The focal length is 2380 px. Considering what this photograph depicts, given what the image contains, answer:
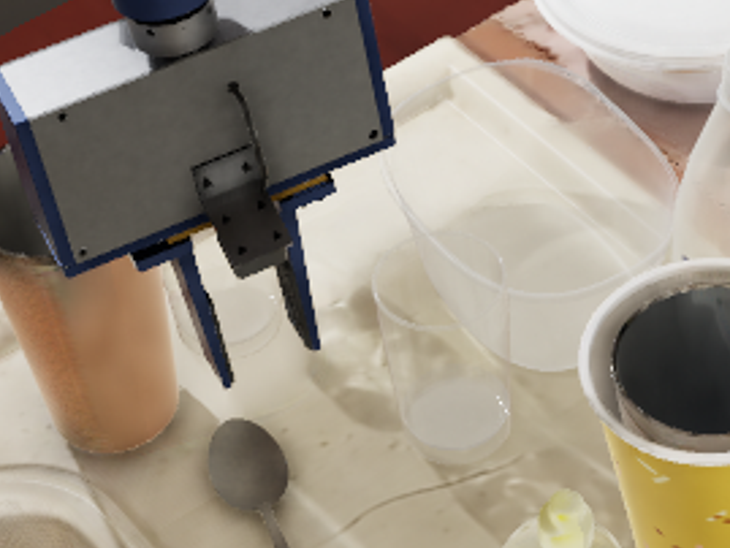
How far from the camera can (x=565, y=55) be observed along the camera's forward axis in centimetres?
142.4

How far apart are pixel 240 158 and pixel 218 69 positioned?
4.5 centimetres

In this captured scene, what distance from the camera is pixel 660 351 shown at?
1.092 metres

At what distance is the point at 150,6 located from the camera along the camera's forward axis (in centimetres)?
94.1

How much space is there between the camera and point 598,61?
1.382 m

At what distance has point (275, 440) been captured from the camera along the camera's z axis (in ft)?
4.100

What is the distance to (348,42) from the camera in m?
0.986

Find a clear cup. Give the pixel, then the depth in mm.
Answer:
(451, 381), 1182 mm

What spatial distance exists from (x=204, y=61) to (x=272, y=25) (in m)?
0.031

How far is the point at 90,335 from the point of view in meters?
1.188

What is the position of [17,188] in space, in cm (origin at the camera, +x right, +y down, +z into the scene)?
(-17.6, -4.3, 121.4)

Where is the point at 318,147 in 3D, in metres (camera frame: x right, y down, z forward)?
(-0.020, -0.054, 1.012)

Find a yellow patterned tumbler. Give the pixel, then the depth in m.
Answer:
[725, 541], 1.060 m

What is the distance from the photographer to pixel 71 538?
1.254 meters
